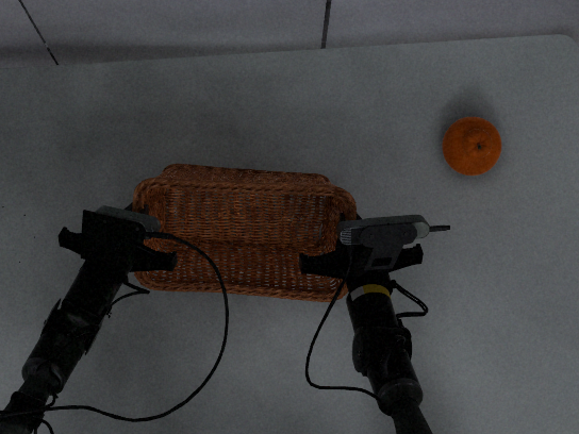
(1) Give the 3D distance separating the orange produce at pixel <468, 138> and the surface at <175, 73>.
Solution: 0.43 m
(2) So how far away from us is the brown wicker basket at pixel <197, 176> in this picture?
Solution: 2.47 m
(3) Next, the distance between the surface at <343, 73> and the brown wicker basket at pixel <197, 176>.
Solution: 0.30 m
(4) How far off is the orange produce at pixel <468, 138> from whoever took this picture?
Solution: 2.55 m
(5) How far is the surface at <102, 28> from me, looking through this camera?
Solution: 2.55 m
